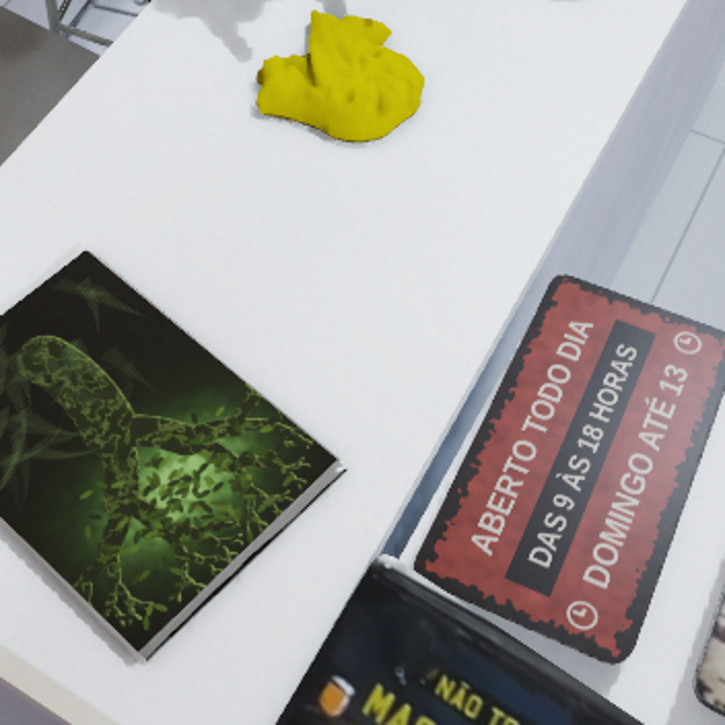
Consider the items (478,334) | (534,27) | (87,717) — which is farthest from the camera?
(534,27)

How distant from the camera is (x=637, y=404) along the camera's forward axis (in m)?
0.969

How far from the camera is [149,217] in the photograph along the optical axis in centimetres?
106.0

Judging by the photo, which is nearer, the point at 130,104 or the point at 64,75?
the point at 130,104

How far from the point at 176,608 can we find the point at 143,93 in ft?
1.657

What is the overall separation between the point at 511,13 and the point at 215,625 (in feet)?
2.192

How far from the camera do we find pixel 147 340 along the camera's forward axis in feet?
3.221

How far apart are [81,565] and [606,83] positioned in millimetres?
652

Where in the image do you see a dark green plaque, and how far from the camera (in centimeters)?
(157, 472), 92.2 centimeters

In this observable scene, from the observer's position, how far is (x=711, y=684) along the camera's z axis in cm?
84.0

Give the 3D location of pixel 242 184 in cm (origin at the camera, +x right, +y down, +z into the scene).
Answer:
(-10.7, -15.7, 108.1)

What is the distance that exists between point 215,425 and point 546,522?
0.261 m

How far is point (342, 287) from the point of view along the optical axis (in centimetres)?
102.7

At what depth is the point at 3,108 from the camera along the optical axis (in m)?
1.931

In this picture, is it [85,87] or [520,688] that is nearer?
[520,688]

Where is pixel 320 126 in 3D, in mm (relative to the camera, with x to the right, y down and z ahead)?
(-38, -213, 1107)

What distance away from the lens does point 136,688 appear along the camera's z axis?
850 millimetres

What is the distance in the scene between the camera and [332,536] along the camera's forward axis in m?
0.911
